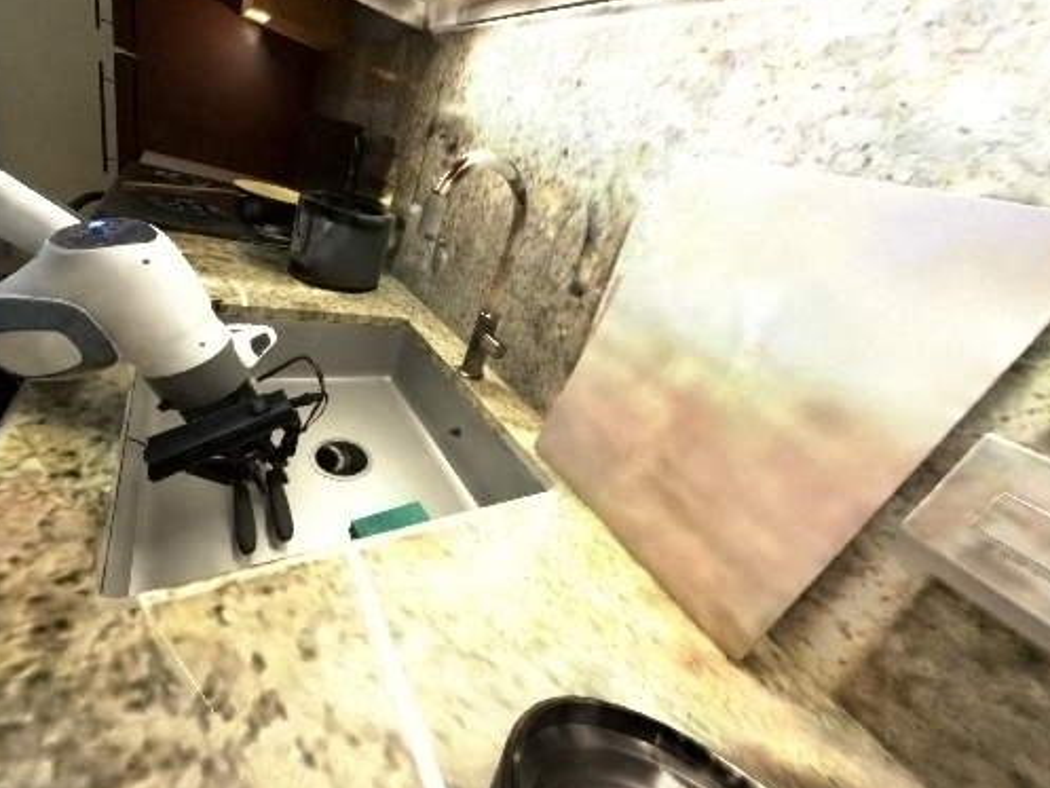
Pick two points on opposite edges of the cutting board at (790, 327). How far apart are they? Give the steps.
Real span ≈ 32.5 cm
Edges: (663, 211), (929, 454)
Span in the image = √((929 - 663)² + (454 - 211)²) = 360 px
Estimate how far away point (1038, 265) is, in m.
0.280
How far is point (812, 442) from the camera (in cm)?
35.6
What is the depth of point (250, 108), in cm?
179.9
